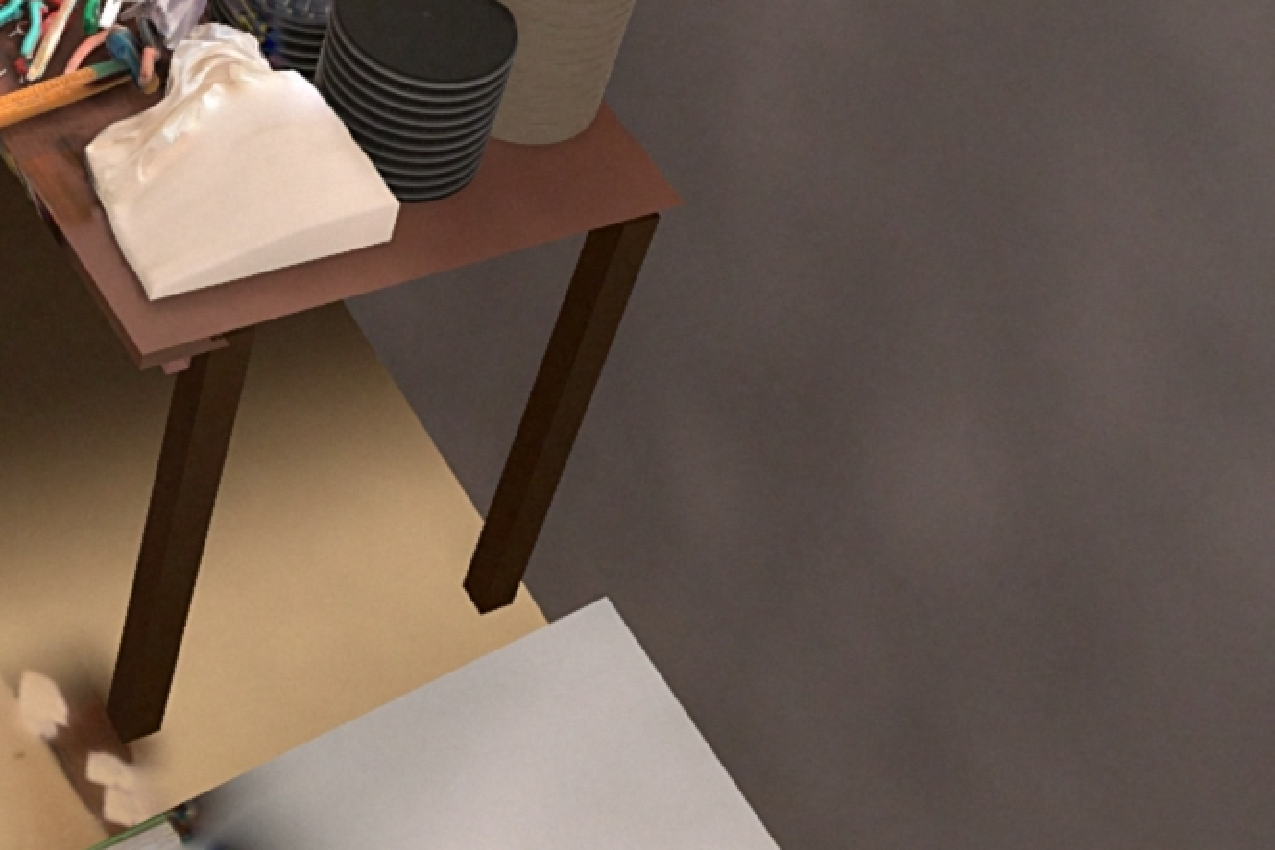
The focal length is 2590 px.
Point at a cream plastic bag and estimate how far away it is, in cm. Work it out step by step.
Pixel: (264, 198)
Endpoints: (121, 250), (330, 107)
Apparent span = sqrt((330 - 121)^2 + (250 - 107)^2) = 253 px
Real span ≈ 27.0 cm
Distance = focal length * real span / apparent span = 2590 * 27.0 / 253 = 276.4 cm
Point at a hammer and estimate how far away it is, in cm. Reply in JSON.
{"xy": [123, 48], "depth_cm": 279.7}
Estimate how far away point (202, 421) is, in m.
2.71
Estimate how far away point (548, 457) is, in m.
3.16
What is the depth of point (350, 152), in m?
2.70
